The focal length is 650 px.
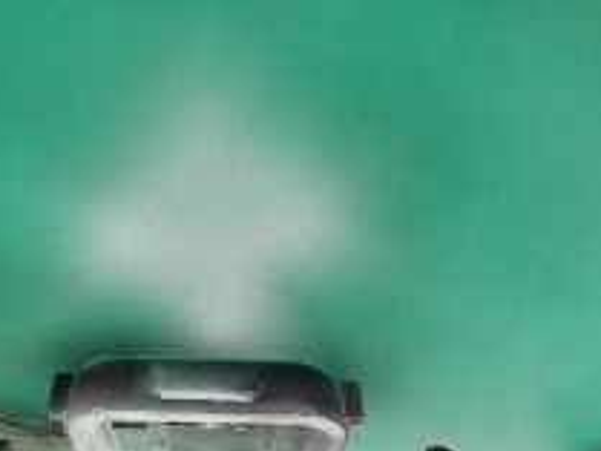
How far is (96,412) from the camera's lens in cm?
9.2

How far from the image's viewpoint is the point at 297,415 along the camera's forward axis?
0.318 ft

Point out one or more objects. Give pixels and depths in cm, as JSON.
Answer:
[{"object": "dark purple case", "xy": [248, 435], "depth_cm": 10.6}]

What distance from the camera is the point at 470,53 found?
62 mm

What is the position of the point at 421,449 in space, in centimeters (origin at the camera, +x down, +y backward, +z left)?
(4.9, -14.4, -2.5)

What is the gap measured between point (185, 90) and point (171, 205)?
17 millimetres

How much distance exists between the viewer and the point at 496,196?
0.078 m

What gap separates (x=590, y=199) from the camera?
0.080 meters

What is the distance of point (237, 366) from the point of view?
100 millimetres

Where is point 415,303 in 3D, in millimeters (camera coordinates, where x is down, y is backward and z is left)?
(11, -95, -15)

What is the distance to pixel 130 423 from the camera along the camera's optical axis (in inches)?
4.06

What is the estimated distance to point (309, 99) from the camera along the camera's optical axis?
0.210 ft
